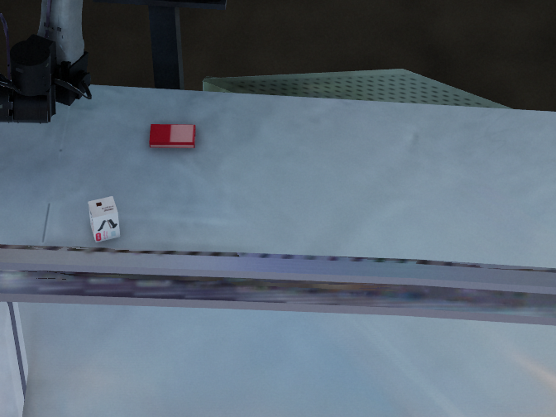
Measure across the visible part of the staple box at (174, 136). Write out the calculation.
True span ≈ 6.6 cm
Edge pixels: (149, 136), (194, 136)
Span in the image = 194 - 149 = 45 px
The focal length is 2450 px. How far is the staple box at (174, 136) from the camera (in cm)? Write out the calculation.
Depth = focal length * true span / span in the image = 2450 * 6.6 / 45 = 359.3 cm
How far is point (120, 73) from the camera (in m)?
4.572
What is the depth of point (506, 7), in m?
4.712
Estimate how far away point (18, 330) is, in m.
3.251
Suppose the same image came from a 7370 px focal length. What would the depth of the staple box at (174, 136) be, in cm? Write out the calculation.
Depth = focal length * true span / span in the image = 7370 * 6.6 / 45 = 1080.9 cm
